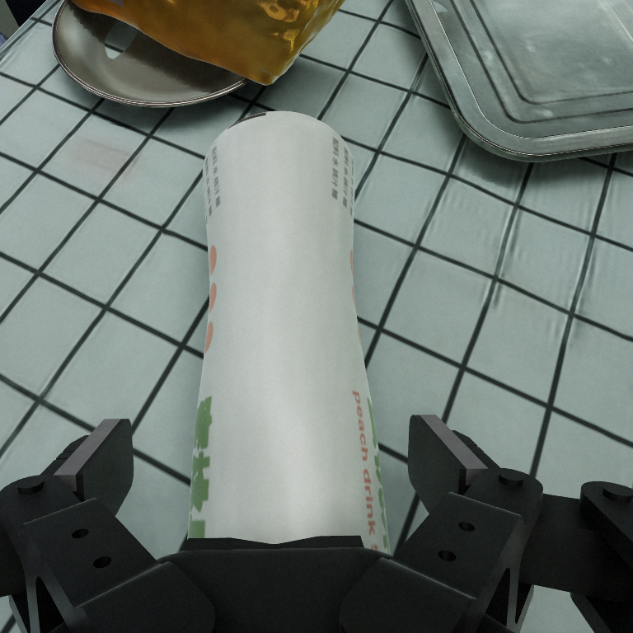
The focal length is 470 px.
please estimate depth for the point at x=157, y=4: 23.2 cm.
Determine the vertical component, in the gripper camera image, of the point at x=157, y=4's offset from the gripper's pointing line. Up by 17.8 cm.
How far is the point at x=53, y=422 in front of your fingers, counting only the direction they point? 3.6 cm.
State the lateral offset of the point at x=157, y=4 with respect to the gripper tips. Left by 5.5 cm.
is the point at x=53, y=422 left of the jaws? Yes.
